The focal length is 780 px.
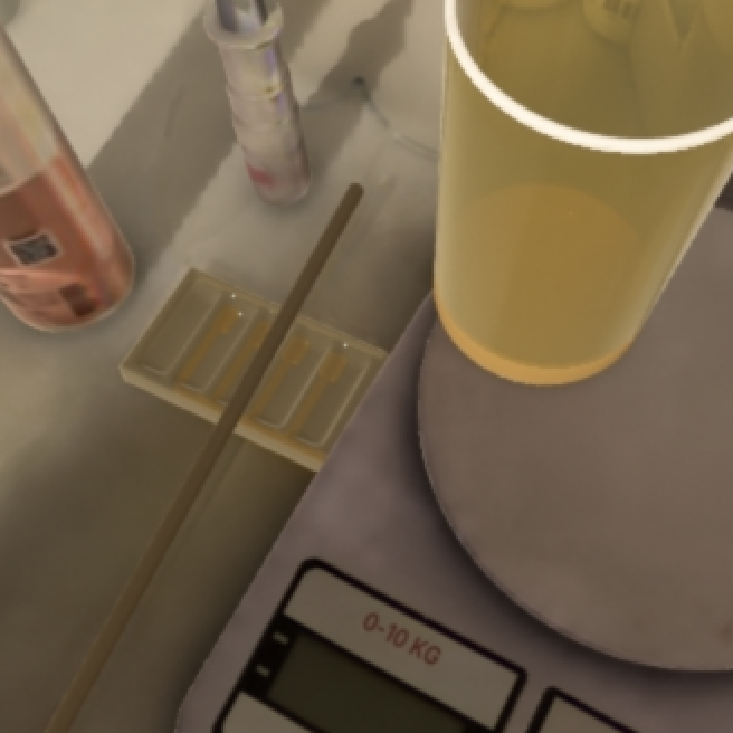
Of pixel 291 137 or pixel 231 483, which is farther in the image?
pixel 291 137

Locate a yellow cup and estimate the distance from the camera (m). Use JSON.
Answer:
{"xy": [611, 139], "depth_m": 0.136}

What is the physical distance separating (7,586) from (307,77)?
0.230 m

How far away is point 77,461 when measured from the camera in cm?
26.8

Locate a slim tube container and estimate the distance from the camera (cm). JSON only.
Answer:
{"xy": [258, 72], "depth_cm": 25.6}

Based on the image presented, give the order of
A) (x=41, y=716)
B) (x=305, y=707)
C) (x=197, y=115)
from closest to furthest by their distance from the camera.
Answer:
(x=305, y=707)
(x=41, y=716)
(x=197, y=115)

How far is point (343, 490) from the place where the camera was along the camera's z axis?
0.229 meters

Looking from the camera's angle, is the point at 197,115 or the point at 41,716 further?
the point at 197,115

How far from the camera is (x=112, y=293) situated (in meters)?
0.285

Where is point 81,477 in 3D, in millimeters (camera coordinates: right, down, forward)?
(-95, 38, 265)

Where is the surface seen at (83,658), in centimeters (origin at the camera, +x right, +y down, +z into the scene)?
(-8.6, 8.9, 23.8)

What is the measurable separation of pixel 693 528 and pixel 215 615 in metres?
0.145

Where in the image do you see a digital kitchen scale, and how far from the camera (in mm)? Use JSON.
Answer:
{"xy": [620, 696], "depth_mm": 199}

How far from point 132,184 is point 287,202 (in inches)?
2.50

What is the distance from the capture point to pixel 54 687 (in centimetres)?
23.5

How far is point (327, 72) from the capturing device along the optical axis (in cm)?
34.2

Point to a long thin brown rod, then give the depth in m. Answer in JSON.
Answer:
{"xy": [242, 398], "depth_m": 0.257}

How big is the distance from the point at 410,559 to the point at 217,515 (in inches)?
2.81

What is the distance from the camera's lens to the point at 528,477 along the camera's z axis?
21.6 cm

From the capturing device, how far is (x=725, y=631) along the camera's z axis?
19.4 centimetres

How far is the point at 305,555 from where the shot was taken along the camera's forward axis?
22.3 centimetres
